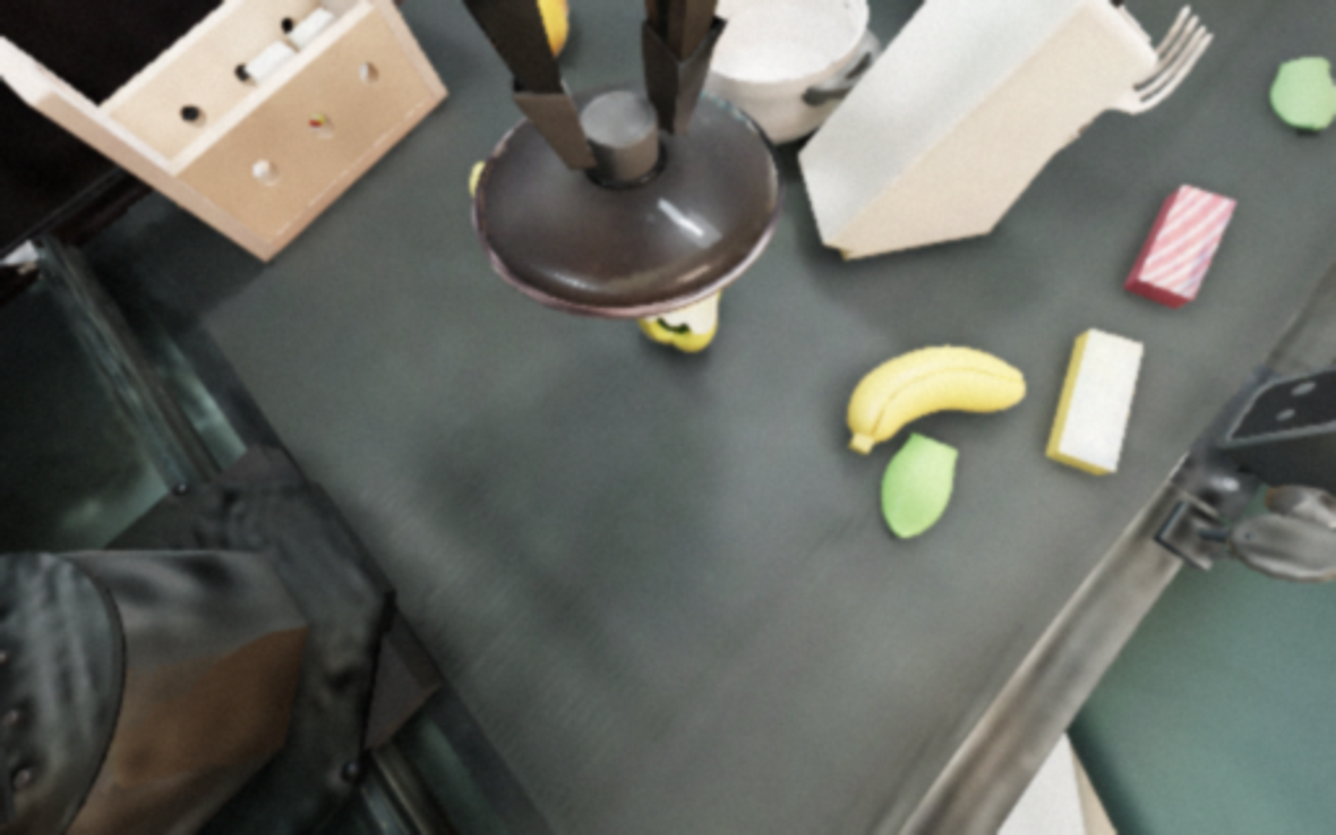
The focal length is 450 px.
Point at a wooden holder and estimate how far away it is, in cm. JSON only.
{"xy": [215, 157], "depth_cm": 30.1}
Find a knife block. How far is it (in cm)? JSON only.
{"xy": [982, 139], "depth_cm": 21.6}
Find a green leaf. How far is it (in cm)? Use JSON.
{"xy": [1298, 87], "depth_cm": 28.6}
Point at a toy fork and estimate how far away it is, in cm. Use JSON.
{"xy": [1136, 105], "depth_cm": 20.7}
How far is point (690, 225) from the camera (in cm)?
15.8
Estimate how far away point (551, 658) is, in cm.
24.4
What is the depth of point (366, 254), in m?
0.349
